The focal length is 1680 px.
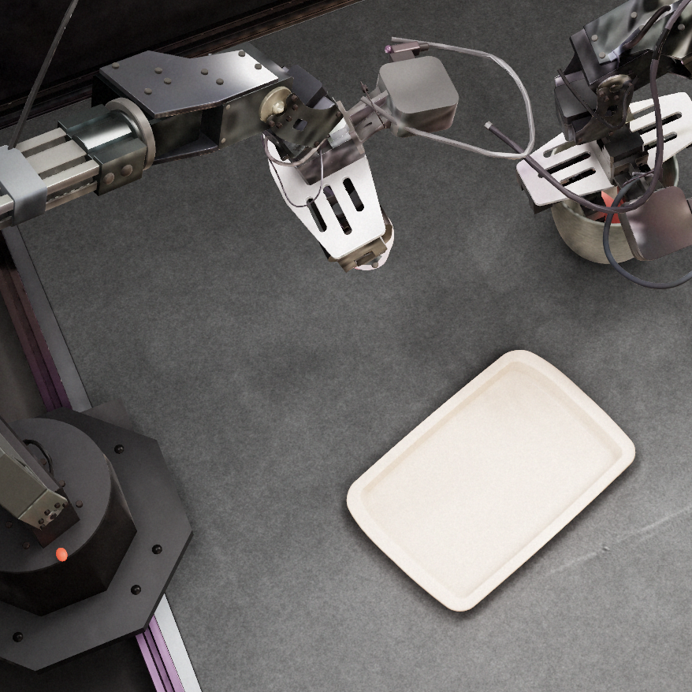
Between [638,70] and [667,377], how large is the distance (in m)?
0.29

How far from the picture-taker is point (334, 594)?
130.6 cm

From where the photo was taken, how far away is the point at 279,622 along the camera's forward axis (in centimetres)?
129.7

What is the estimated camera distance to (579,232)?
1.37m

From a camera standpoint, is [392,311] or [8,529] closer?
[8,529]

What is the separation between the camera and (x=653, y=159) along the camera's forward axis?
1.31m

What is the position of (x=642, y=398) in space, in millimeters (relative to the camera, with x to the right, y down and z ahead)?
(243, 43, 1375)

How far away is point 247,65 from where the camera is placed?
42.34 inches

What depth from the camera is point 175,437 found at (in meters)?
1.38

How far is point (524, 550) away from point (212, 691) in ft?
0.86

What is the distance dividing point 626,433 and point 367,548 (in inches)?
9.08

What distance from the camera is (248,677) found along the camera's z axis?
127.7 centimetres

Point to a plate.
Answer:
[427,492]

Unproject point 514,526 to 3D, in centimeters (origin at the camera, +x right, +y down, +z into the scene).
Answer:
(13.2, 14.2, 132.3)

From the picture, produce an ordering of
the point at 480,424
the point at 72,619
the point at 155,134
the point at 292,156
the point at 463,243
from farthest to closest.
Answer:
1. the point at 463,243
2. the point at 480,424
3. the point at 72,619
4. the point at 292,156
5. the point at 155,134

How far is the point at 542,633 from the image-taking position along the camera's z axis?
1.28 metres

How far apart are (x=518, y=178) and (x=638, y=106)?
110 millimetres

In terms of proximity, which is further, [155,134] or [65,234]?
[65,234]
